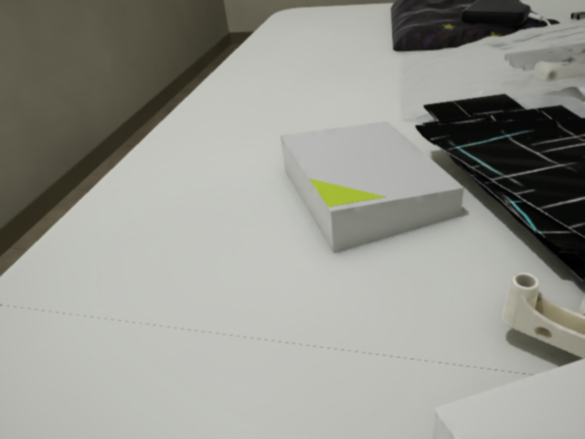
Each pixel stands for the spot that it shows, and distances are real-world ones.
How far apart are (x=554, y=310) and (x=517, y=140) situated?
0.676 ft

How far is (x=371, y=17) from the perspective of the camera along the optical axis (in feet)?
3.134

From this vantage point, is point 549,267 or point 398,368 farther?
point 549,267

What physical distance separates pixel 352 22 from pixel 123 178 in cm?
60.6

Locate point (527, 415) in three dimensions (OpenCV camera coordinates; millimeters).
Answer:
(75, 62, 156)

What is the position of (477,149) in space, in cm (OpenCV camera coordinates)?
(16.5, -6.2, 43.9)

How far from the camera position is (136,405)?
0.982 feet

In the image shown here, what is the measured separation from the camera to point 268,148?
55.5 cm

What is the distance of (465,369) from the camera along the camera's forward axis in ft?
0.969

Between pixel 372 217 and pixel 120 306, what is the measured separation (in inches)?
8.05

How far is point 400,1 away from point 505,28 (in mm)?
265

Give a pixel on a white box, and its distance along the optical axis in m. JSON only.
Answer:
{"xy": [354, 186], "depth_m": 0.401}

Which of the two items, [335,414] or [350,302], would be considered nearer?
[335,414]

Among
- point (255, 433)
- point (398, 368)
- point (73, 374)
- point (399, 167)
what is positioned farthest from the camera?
point (399, 167)

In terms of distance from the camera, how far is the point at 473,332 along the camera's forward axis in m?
0.317

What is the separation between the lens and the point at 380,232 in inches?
15.65

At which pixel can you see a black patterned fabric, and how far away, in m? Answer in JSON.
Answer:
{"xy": [529, 162], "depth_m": 0.413}

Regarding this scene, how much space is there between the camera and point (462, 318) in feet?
1.075

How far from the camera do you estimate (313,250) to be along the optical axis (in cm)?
40.2
